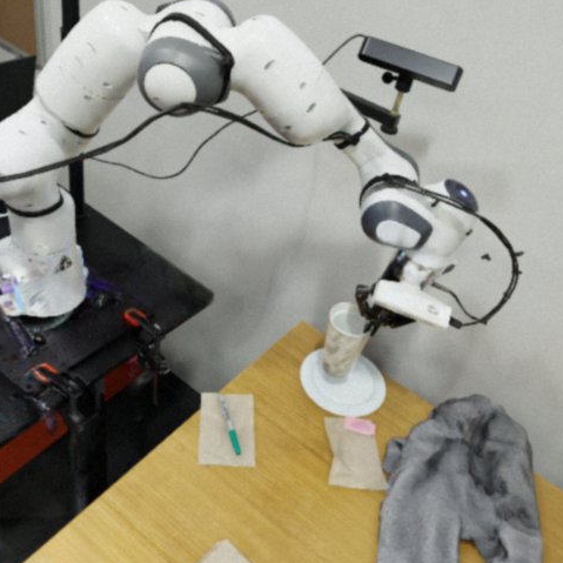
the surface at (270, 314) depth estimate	1.76 metres
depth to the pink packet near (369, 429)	1.23 metres
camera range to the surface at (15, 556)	1.67 metres
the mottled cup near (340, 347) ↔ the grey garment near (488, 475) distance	0.38 metres
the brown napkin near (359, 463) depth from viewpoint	1.17 metres
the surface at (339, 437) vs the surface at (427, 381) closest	the surface at (339, 437)
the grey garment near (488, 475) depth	1.19 metres
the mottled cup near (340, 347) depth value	1.19 metres
